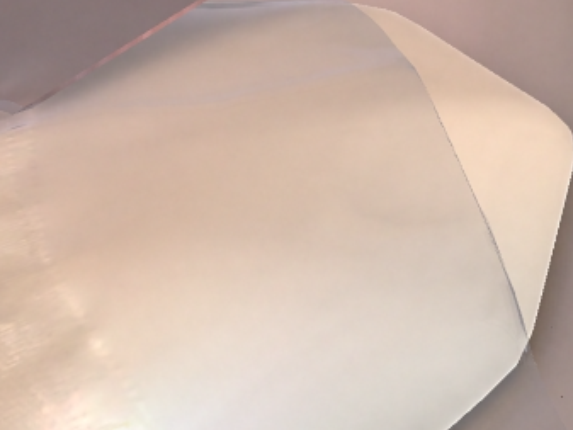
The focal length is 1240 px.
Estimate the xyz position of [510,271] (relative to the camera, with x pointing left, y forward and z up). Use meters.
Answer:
(-0.070, 0.387, -0.018)

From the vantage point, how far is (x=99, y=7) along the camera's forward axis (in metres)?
0.46

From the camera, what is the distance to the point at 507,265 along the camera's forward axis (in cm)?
38.7

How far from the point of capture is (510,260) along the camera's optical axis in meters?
0.39

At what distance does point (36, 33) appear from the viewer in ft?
1.48

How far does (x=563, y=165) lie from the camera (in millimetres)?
432

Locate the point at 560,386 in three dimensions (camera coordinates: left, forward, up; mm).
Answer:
(-84, 381, -53)

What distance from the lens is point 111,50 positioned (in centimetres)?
43.4

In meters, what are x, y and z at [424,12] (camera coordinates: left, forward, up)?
(-0.060, 0.540, 0.089)

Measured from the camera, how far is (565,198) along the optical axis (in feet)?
1.42

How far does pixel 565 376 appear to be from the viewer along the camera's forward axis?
0.38 metres

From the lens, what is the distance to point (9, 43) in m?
0.45
